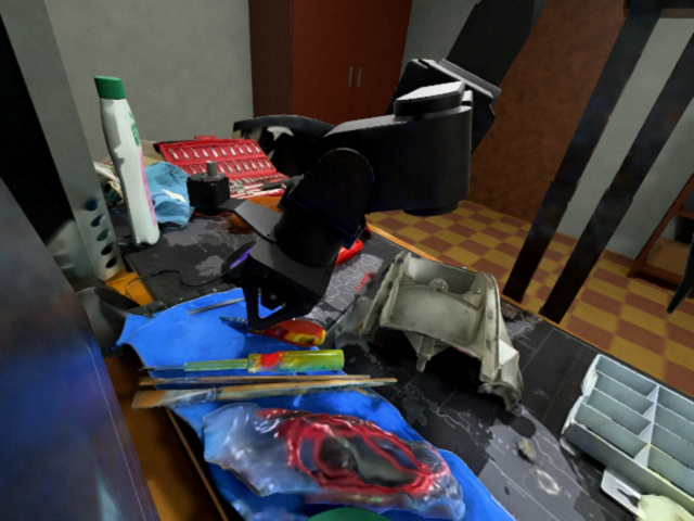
> Now find how far the red socket set case near (245, 159) is from the white bottle near (139, 228).
A. 0.18 m
B. 0.04 m
C. 0.09 m
D. 0.39 m
D
> Report the depth value at the white bottle near (139, 228).
A. 0.49 m
B. 0.78 m
A
> what depth is the red socket set case near (245, 159) at
A. 0.81 m
B. 1.50 m
A
